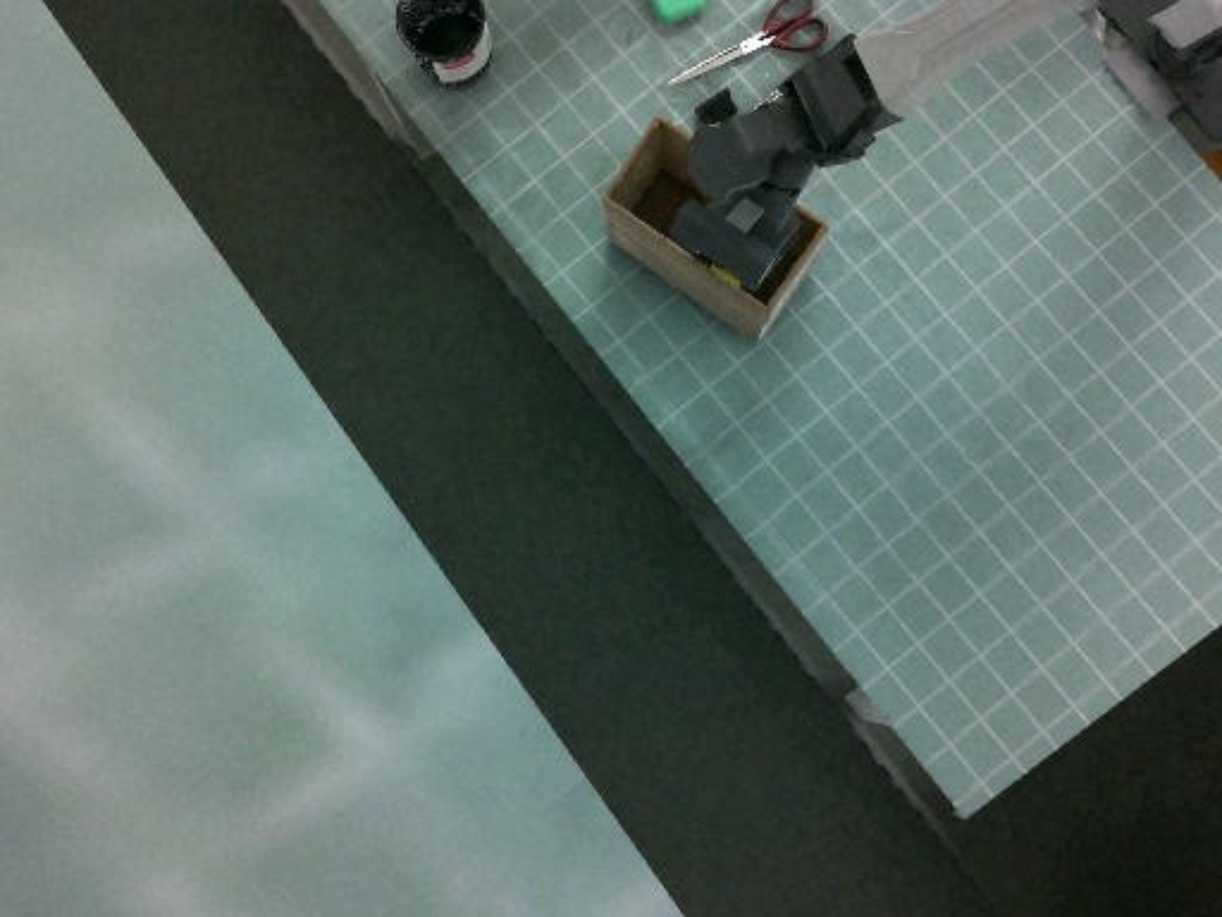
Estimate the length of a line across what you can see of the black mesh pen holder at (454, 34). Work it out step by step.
Physical size ~ 9.3 cm
Edges: (403, 45), (491, 45)
Size in the image = 491 - 403 = 88 px
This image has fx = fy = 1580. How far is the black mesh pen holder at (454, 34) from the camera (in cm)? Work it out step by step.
Distance = focal length * physical size / size in the image = 1580 * 9.3 / 88 = 167.0 cm
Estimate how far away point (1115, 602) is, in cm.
152.9
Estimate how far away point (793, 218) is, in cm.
144.2
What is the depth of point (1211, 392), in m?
1.552
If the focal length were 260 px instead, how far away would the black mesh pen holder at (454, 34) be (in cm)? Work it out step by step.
Distance = focal length * physical size / size in the image = 260 * 9.3 / 88 = 27.5 cm
